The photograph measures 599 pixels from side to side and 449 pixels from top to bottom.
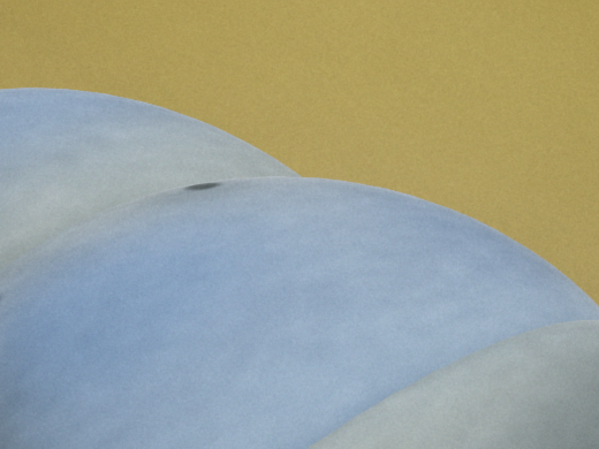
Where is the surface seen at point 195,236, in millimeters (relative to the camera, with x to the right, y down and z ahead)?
(-16, 2, 313)

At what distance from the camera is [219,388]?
0.29 metres

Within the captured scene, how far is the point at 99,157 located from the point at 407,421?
8.6cm

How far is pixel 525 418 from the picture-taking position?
0.939 feet

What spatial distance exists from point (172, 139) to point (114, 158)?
0.048ft

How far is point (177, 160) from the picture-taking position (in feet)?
1.15

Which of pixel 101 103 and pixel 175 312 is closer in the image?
pixel 175 312

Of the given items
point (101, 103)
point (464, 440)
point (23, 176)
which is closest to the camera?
point (464, 440)

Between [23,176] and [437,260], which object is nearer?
[437,260]

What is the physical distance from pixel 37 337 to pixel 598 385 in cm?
8.0

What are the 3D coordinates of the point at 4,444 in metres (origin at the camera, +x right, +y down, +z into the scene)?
(-0.041, 0.031, 0.296)

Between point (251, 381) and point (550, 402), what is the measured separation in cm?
4.1

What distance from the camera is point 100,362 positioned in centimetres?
29.6

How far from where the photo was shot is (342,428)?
287mm

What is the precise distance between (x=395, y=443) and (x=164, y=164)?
85 millimetres

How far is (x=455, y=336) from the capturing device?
302 millimetres

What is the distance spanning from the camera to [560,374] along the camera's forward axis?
295mm

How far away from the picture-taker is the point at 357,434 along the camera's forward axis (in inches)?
11.19

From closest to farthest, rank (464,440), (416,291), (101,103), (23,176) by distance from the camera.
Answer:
(464,440), (416,291), (23,176), (101,103)

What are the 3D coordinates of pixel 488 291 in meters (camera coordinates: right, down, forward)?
(0.028, 0.010, 0.313)

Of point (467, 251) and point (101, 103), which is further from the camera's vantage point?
point (101, 103)

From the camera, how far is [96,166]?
343 mm

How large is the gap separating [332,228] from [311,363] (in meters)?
0.03
